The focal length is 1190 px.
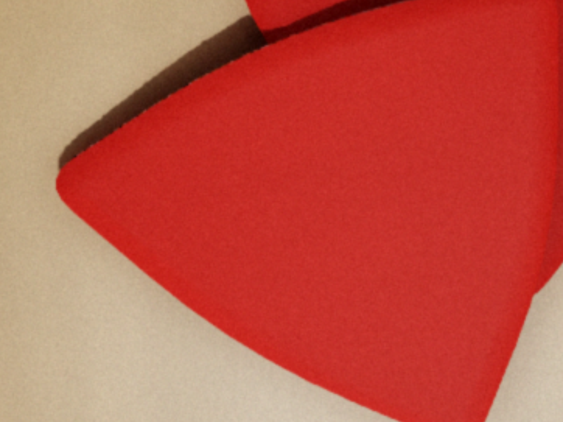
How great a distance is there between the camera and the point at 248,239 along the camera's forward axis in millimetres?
90

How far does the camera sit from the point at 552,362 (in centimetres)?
9.7

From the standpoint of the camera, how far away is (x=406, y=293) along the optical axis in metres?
0.09

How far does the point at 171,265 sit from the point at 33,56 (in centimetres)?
1.9

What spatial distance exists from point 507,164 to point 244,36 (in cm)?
2.1

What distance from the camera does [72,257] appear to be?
94 millimetres

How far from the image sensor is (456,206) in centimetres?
8.7

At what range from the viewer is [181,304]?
0.10 metres

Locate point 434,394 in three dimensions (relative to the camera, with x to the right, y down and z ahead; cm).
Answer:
(1.2, 1.5, 9.5)

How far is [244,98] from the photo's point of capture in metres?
0.08

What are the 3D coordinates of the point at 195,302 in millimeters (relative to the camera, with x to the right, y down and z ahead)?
(-7, 7, 93)

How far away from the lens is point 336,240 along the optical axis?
8.9 cm

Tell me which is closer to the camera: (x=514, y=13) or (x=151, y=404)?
(x=514, y=13)

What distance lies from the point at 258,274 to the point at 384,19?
23mm

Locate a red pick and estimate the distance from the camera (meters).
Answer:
(297,220), 0.088 meters
